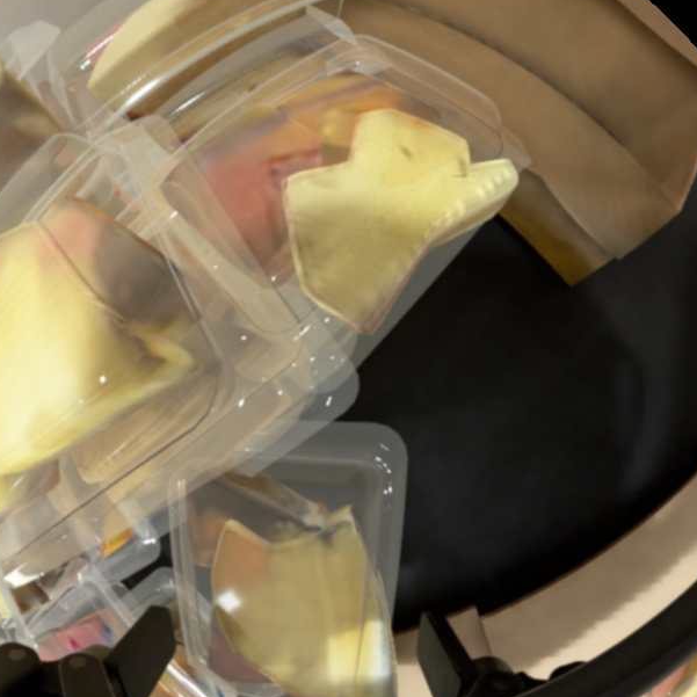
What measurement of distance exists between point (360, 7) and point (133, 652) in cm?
23.7

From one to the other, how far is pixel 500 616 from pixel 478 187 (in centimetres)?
16.8

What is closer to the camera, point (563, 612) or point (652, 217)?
point (652, 217)

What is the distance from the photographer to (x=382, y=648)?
0.092 meters

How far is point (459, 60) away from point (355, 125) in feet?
0.186

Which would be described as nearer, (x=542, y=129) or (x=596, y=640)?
(x=542, y=129)

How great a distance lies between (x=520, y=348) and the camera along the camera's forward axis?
0.488ft

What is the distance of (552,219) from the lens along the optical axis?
12.7cm

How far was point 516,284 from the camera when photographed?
153 mm

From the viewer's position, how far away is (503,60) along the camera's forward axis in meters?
0.079

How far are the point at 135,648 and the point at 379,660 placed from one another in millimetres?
86

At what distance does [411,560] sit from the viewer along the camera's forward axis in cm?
13.9

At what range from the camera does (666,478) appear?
0.129 m

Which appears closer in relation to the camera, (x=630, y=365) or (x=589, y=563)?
(x=589, y=563)

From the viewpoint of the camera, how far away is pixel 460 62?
9.1 centimetres

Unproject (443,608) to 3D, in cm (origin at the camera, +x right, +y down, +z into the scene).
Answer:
(5.1, 12.6, 13.3)

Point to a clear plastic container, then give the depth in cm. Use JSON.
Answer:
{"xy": [271, 570], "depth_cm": 9.2}

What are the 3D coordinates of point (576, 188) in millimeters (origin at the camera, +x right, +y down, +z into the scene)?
(81, -57, 95)
